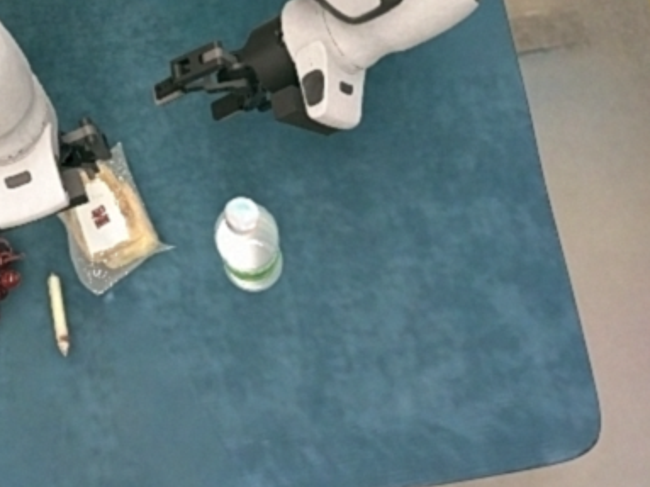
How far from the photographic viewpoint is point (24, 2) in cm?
109.4

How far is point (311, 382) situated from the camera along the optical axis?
1020mm

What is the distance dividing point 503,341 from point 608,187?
0.961 m

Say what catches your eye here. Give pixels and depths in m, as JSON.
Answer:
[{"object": "grapes", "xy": [4, 284], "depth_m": 0.977}, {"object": "clear water bottle", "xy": [248, 253], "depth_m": 0.870}]

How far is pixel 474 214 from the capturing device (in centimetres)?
108.0

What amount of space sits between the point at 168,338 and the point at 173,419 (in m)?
0.092

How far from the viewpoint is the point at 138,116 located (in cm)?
107.3

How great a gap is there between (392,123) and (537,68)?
37.67 inches

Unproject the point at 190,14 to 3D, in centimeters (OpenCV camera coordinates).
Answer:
(-16.3, -27.6, 110.8)

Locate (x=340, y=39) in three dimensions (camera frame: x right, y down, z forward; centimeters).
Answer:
(1.2, -18.2, 83.5)

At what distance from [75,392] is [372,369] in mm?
335

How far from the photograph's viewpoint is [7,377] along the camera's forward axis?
0.990 metres

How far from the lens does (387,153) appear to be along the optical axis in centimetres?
108.7

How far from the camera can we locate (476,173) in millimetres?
1091

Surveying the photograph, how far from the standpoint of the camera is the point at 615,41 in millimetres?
1985
